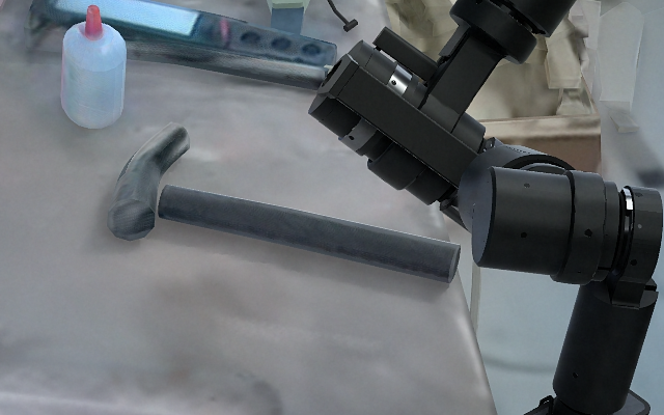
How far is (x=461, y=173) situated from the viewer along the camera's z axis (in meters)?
1.75

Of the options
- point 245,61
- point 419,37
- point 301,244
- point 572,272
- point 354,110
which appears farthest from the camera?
point 419,37

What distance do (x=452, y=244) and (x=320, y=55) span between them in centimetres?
27.7

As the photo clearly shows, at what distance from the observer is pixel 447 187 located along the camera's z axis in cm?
176.6

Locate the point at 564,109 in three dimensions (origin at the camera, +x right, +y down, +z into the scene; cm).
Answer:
(30.5, -12.8, 329.7)

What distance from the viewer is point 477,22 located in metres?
1.76

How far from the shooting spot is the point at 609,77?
3471mm

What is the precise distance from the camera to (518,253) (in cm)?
146.0

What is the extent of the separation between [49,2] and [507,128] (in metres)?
1.00

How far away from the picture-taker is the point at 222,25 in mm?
2323

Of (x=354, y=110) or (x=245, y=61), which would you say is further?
(x=245, y=61)

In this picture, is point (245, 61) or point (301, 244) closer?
point (301, 244)

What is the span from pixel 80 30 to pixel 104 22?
4.37 inches

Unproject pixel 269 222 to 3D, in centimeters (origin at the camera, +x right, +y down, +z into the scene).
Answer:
(-5.3, 1.3, 212.9)

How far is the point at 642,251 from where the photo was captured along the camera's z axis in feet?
4.81

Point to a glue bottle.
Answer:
(99, 94)

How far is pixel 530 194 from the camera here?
57.41 inches

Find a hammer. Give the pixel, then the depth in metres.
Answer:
[279, 227], 2.127 metres

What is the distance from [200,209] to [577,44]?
4.288 feet
